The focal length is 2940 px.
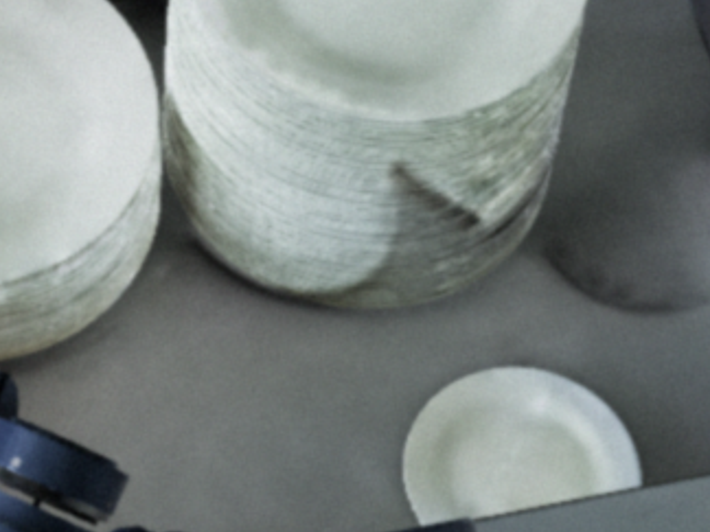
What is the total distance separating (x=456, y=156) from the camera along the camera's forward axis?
173.4 centimetres

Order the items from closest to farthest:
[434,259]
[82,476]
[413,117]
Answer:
[82,476]
[413,117]
[434,259]

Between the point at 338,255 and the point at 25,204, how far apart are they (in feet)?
0.63

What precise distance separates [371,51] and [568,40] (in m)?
0.12

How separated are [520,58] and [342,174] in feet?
0.41

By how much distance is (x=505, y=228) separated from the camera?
1830 mm

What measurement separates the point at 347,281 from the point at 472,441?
12.5cm

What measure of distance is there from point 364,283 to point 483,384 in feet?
0.32

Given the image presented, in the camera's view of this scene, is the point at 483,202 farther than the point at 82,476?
Yes

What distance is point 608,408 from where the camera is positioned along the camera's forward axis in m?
1.82

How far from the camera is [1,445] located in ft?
4.00

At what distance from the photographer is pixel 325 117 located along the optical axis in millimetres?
1701

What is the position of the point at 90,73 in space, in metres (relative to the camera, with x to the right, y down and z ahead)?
(-0.163, -0.119, 1.817)

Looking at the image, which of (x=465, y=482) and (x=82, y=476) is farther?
(x=465, y=482)

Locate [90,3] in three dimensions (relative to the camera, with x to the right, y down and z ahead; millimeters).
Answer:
(-165, -164, 1832)

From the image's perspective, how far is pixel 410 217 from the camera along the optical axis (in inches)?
69.74

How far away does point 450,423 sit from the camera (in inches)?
71.31

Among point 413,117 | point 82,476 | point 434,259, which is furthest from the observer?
point 434,259

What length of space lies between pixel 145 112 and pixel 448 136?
7.87 inches

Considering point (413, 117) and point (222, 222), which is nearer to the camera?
point (413, 117)

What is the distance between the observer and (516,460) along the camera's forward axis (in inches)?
71.30

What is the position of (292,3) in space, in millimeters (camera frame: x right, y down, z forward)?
(-37, -156, 1746)

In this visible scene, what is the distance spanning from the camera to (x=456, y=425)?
1.81 meters
